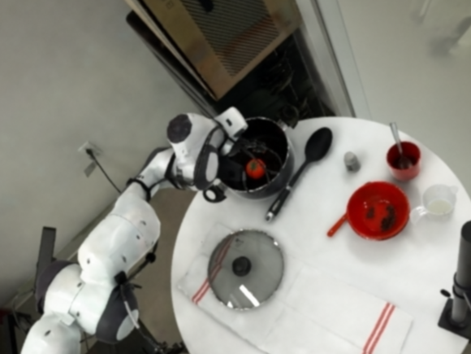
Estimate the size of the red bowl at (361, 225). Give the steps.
True span: about 16.3 cm
Opposite edges: (345, 210), (410, 210)
Span in the image = 410 - 345 = 65 px
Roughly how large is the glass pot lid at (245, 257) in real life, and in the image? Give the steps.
True span: about 24.7 cm
Opposite edges: (245, 228), (245, 309)
Span in the image = 309 - 228 = 81 px
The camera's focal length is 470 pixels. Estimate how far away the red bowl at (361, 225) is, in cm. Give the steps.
Distance from the camera = focal length * true span / span in the image = 470 * 16.3 / 65 = 117.9 cm
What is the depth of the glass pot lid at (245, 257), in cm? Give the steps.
Distance from the camera = focal length * true span / span in the image = 470 * 24.7 / 81 = 143.3 cm
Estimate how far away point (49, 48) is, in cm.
177.7
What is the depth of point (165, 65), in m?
1.771
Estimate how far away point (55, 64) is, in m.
1.837
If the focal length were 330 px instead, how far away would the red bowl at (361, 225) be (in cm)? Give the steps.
Distance from the camera = focal length * true span / span in the image = 330 * 16.3 / 65 = 82.8 cm
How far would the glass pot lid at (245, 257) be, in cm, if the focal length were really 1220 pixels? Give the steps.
Distance from the camera = focal length * true span / span in the image = 1220 * 24.7 / 81 = 372.0 cm
